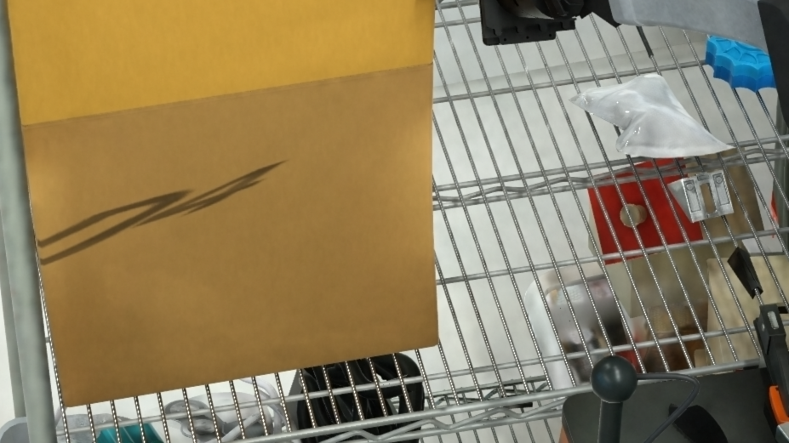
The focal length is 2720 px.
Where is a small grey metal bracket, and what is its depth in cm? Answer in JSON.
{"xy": [692, 190], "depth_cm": 239.6}
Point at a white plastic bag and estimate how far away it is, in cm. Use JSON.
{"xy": [644, 129], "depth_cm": 242.7}
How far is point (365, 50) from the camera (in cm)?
204.9
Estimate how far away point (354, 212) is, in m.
2.163
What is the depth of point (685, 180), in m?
2.396
